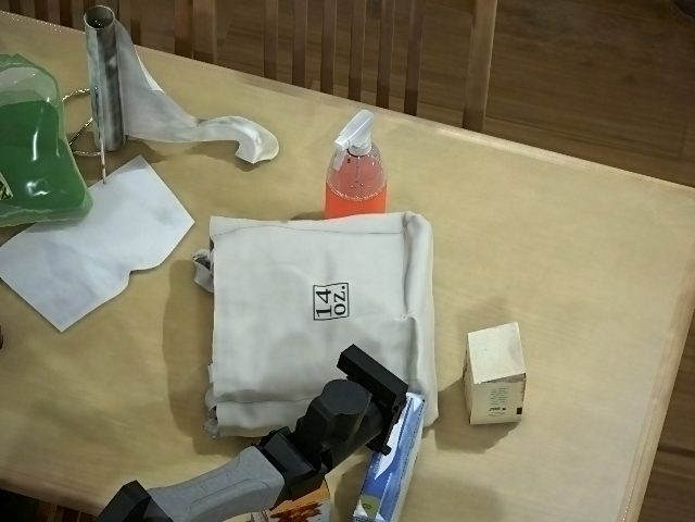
The depth of the cream box at (487, 402) is 11 ft.
The depth of the spot at (251, 313) is 11 ft.
The depth of the spot at (275, 39) is 12 ft.
The depth of the roll at (119, 71) is 11 ft.
The depth of the white paper sheet at (138, 212) is 11 ft.
The depth of the spot at (402, 451) is 10 ft.
From the camera's viewpoint, the closer of the spot at (338, 95) and the spot at (371, 327) is the spot at (371, 327).
